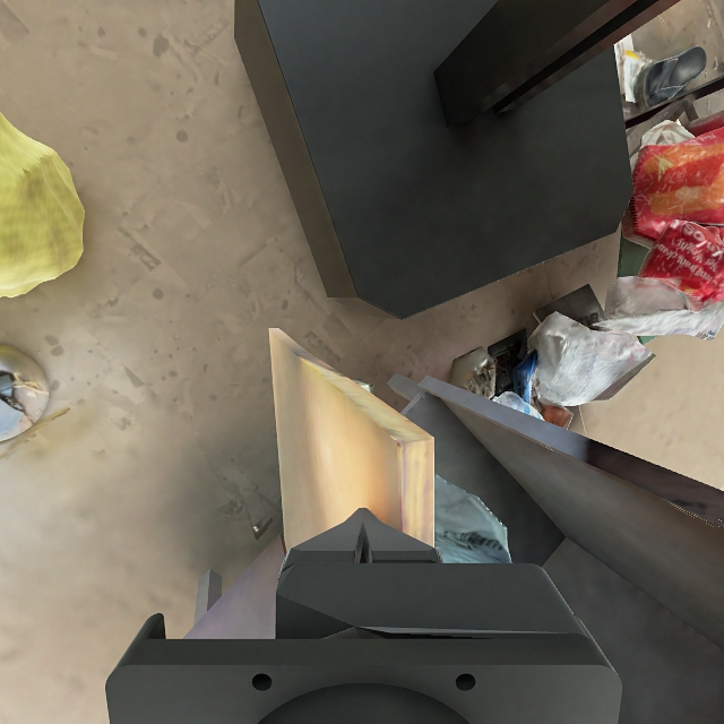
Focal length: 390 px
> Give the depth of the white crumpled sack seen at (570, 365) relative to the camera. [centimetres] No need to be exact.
Around 94 cm.
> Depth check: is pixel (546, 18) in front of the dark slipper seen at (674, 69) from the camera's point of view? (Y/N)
Y
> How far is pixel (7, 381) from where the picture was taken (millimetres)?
660 mm from the camera.
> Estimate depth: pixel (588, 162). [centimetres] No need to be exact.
Pixel (588, 162) sits about 72 cm away.
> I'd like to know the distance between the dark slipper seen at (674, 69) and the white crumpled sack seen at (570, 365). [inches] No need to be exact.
About 35 in.
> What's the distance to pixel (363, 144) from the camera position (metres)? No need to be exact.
About 0.59 m.
